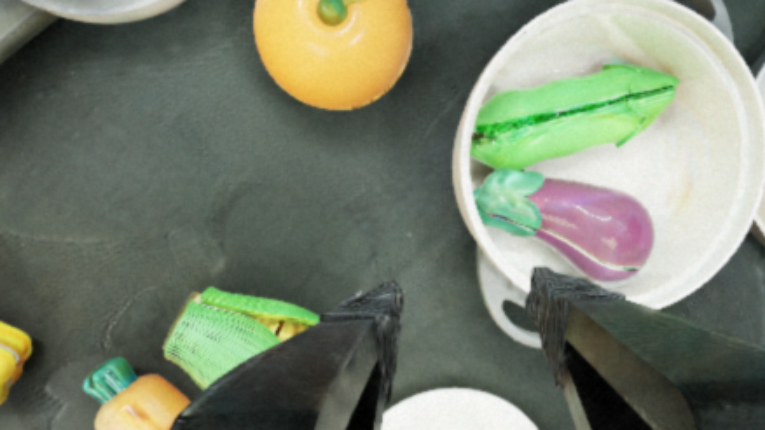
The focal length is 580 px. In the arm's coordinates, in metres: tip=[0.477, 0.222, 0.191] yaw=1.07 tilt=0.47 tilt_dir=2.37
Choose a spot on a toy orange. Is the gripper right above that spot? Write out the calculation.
Toy orange: pixel (303, 18)
Where the gripper would land: (417, 246)
Gap right in the picture ≈ -0.040 m
Gap up in the picture ≈ 0.085 m
Picture right, in the arm's axes = (cos(yaw), sin(yaw)) = (cos(1.07), sin(1.07)) = (0.480, 0.877)
Picture up, in the arm's axes = (-sin(yaw), cos(yaw)) = (-0.877, 0.480)
Move = gap right · picture right + gap up · picture up = -0.040 · (0.480, 0.877) + 0.085 · (-0.877, 0.480) = (-0.094, 0.006) m
Target = tip + move = (0.477, 0.222) + (-0.094, 0.006) = (0.383, 0.228) m
Distance to move = √((-0.094)² + 0.006²) = 0.094 m
Lined up (within 0.02 m)? 0.094 ≥ 0.02, so no
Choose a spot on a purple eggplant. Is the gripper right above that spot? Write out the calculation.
Purple eggplant: pixel (594, 212)
Where the gripper would land: (417, 246)
Gap right in the picture ≈ 0.069 m
Gap up in the picture ≈ 0.013 m
Picture right, in the arm's axes = (cos(yaw), sin(yaw)) = (cos(1.07), sin(1.07)) = (0.480, 0.877)
Picture up, in the arm's axes = (-sin(yaw), cos(yaw)) = (-0.877, 0.480)
Move = gap right · picture right + gap up · picture up = 0.069 · (0.480, 0.877) + 0.013 · (-0.877, 0.480) = (0.022, 0.067) m
Target = tip + move = (0.477, 0.222) + (0.022, 0.067) = (0.499, 0.289) m
Distance to move = √(0.022² + 0.067²) = 0.071 m
Lined up (within 0.02 m)? 0.071 ≥ 0.02, so no
